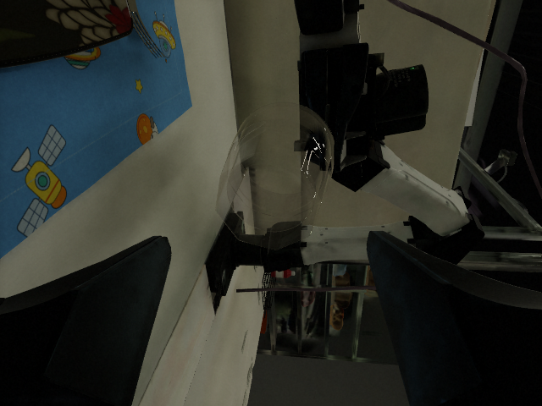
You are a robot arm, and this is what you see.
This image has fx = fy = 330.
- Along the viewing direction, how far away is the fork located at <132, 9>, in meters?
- 0.321 meters.
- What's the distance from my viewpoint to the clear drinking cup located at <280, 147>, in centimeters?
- 19.3 centimeters.
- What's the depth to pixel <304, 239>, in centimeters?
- 59.8 centimeters.
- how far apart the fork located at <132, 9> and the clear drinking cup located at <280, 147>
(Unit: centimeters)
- 24.8 centimeters.
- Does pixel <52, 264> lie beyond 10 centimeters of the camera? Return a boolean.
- True
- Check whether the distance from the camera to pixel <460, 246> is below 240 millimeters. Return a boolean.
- False
